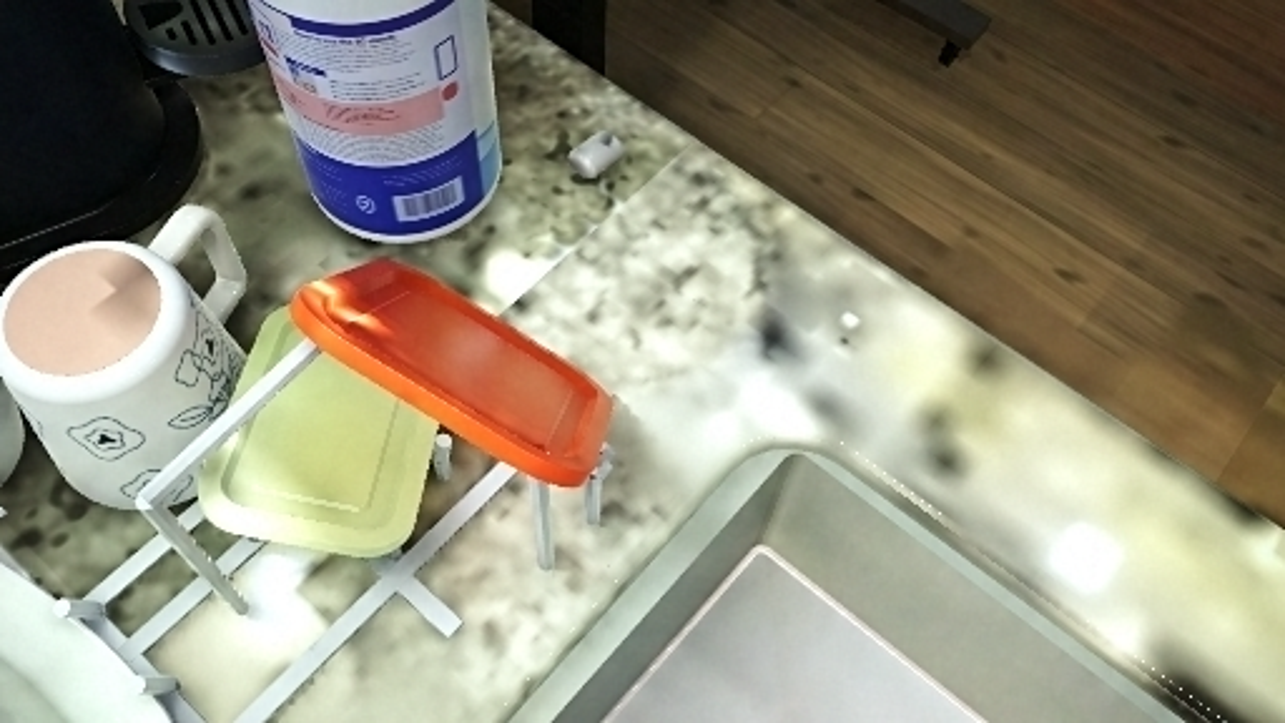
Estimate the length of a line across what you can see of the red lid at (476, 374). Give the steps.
Actual size: about 13.1 cm
Edges: (321, 279), (601, 451)
Size in the image = sqrt((601 - 321)^2 + (451 - 279)^2) = 329 px
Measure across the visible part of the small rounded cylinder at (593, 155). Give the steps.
Actual size: about 3.0 cm
Edges: (574, 169), (617, 139)
Size in the image = sqrt((617 - 574)^2 + (169 - 139)^2) = 52 px
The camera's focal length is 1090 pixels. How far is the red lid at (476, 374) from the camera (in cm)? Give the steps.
Depth = focal length * actual size / size in the image = 1090 * 13.1 / 329 = 43.4 cm
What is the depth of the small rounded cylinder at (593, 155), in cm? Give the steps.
Depth = focal length * actual size / size in the image = 1090 * 3.0 / 52 = 62.9 cm
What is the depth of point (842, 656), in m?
0.646
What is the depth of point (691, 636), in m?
0.648
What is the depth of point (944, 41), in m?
1.936
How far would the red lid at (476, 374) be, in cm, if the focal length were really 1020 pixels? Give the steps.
Depth = focal length * actual size / size in the image = 1020 * 13.1 / 329 = 40.6 cm
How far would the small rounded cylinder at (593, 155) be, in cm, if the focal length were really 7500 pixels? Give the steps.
Depth = focal length * actual size / size in the image = 7500 * 3.0 / 52 = 432.7 cm
